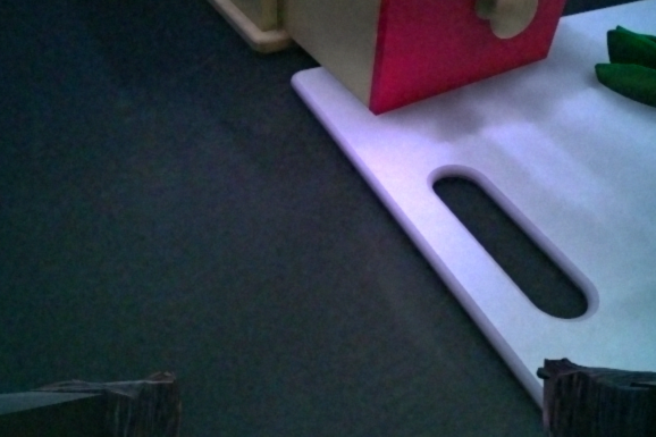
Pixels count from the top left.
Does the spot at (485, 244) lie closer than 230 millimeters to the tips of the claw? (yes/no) yes
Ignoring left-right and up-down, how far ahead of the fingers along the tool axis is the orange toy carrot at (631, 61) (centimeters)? 20.7
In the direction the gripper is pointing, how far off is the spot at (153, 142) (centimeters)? 17.5
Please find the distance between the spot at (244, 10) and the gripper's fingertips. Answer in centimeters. 28.1
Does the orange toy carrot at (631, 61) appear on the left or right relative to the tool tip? right
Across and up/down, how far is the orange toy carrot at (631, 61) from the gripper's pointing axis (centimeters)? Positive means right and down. 14.5, -6.7
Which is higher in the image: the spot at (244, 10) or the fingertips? the spot at (244, 10)
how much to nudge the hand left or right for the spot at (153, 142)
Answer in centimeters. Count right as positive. -8.1
